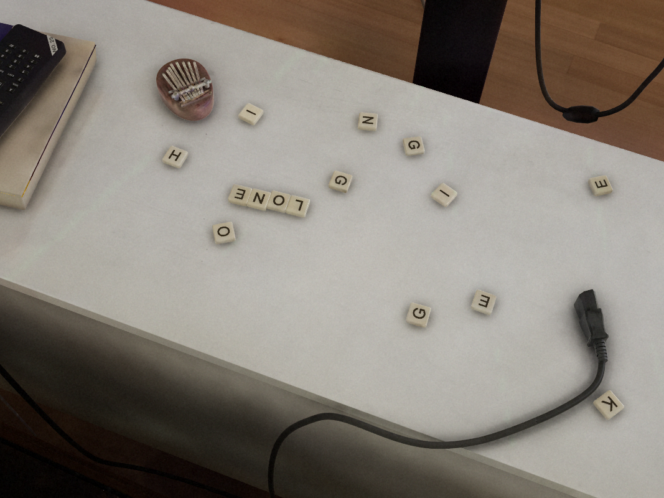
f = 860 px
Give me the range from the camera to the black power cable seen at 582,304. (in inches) Looking through the camera, the black power cable seen at 582,304 is about 30.2 inches away.
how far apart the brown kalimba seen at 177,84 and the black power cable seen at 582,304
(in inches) The estimated distance from the black power cable seen at 582,304 to the brown kalimba seen at 177,84 is 17.6 inches.
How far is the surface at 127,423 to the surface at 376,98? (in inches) The estimated distance from the surface at 376,98 to the surface at 127,423 is 22.3 inches.
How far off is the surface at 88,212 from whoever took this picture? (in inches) The distance from the camera to the surface at 88,212 is 32.4 inches.
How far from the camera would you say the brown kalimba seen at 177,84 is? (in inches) The distance from the camera to the brown kalimba seen at 177,84 is 34.2 inches.
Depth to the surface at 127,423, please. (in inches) The depth of the surface at 127,423 is 45.5 inches.
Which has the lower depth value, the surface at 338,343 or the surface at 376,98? Measured from the camera, the closer of the surface at 338,343 and the surface at 376,98 is the surface at 338,343.
